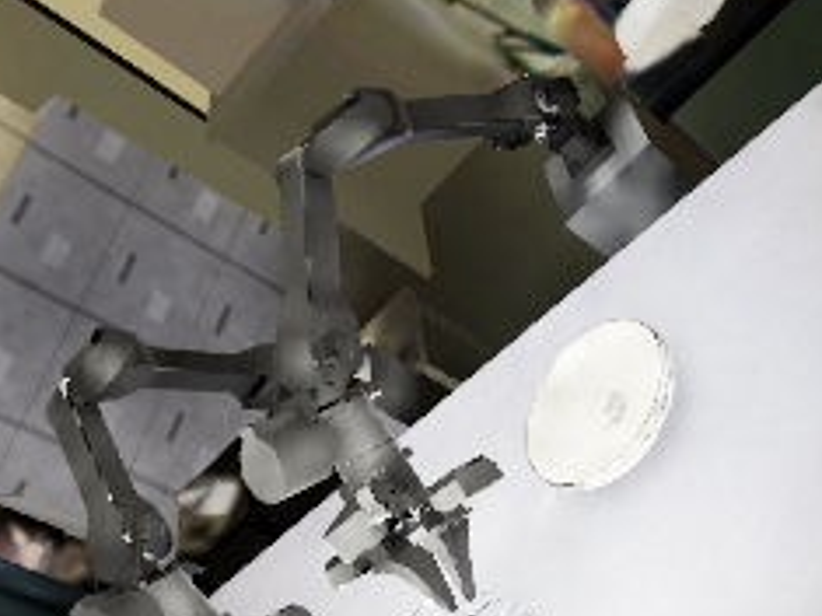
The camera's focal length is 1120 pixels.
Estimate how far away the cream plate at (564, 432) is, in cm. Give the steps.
Real size ~ 17.9 cm
Opposite edges: (532, 468), (660, 339)
Size in the image = sqrt((660 - 532)**2 + (468 - 339)**2) = 182 px
Depth = focal length * real size / size in the image = 1120 * 17.9 / 182 = 110.2 cm
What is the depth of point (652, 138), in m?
1.32
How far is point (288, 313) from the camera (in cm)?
99.2
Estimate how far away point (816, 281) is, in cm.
98.4
